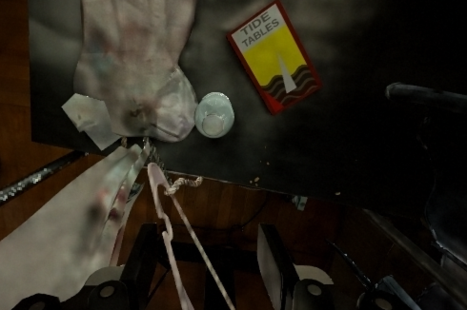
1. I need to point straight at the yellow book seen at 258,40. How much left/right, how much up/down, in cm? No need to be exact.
About 10cm to the right and 14cm up.
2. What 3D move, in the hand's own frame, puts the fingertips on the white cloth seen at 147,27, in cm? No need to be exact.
10cm to the left, 16cm up and 38cm forward.
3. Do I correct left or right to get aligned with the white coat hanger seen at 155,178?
I'm going with left.
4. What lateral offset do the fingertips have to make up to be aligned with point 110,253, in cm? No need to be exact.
Maybe 11cm to the left.
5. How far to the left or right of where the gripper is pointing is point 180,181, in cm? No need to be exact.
4cm to the left, roughly.
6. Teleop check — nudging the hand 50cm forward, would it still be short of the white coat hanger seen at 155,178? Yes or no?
No
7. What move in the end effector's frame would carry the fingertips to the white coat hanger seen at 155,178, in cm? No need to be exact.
It's 8cm to the left, 7cm down and 25cm forward.
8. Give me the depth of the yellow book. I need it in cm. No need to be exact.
The camera is 46cm from the yellow book.
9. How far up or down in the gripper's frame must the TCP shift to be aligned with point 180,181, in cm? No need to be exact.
The up/down offset of point 180,181 from the tool axis, in the tool frame, is 9cm down.
